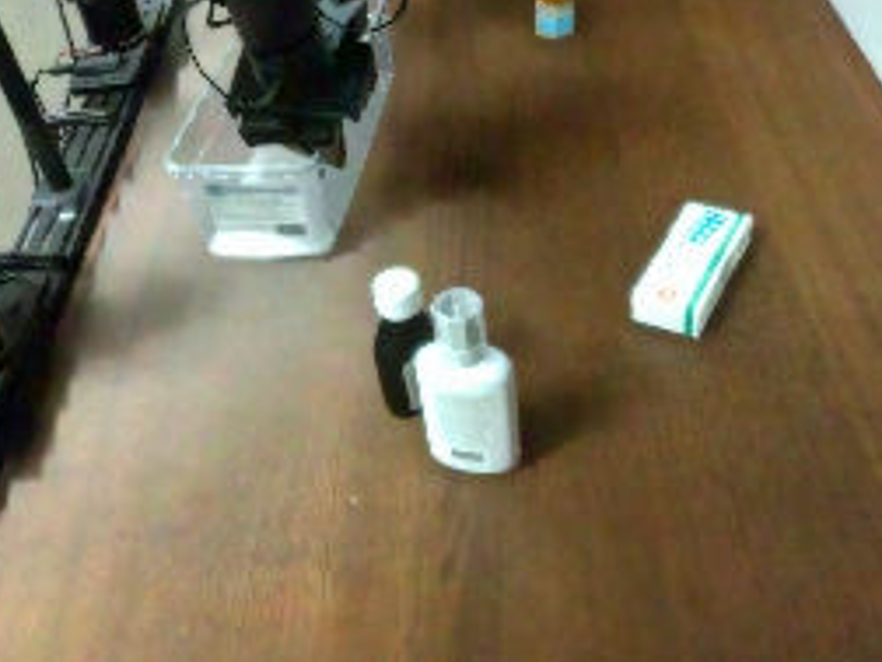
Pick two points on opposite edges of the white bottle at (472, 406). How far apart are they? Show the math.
Real size ≈ 6.2 cm
Edges: (424, 410), (517, 404)
Size in pixels = √((517 - 424)² + (410 - 404)²) = 93 px
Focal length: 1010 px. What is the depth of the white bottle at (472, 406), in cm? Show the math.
Depth = focal length · real size / size in pixels = 1010 · 6.2 / 93 = 67.3 cm
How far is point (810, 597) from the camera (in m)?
0.583
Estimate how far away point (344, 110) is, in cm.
71.8
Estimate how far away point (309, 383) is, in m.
0.762
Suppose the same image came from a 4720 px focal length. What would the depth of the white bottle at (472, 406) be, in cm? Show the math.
Depth = focal length · real size / size in pixels = 4720 · 6.2 / 93 = 314.7 cm
